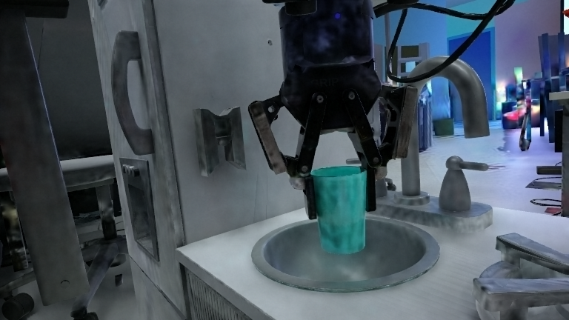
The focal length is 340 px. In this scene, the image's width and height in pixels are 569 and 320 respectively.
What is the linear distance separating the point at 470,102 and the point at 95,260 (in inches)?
47.56

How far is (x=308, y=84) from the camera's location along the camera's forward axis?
0.267 metres

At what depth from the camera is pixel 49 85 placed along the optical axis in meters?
1.269

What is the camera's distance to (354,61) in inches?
9.97

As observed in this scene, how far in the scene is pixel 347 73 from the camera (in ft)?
0.884

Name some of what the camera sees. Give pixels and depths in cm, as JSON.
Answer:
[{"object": "grey sink bowl", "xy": [298, 261], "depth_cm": 36.0}, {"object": "faucet handle", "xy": [456, 195], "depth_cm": 32.9}, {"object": "teal cup", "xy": [339, 202], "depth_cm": 27.2}]

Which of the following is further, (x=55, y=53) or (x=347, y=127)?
(x=55, y=53)

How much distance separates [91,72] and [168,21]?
1.207 metres

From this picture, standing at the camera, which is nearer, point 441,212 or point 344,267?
point 441,212

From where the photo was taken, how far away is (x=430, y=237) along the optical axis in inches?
11.90

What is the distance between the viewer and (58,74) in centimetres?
127.9

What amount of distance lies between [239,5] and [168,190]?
0.710ft

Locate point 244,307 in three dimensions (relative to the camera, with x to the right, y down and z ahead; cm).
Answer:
(-2.8, 10.3, 23.6)

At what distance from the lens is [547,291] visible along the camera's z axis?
16.7 cm

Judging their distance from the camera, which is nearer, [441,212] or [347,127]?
[347,127]

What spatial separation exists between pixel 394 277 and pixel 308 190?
0.092 meters

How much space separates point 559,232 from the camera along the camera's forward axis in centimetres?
29.4

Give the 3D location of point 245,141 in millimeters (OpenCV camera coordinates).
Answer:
(-45, -22, 388)
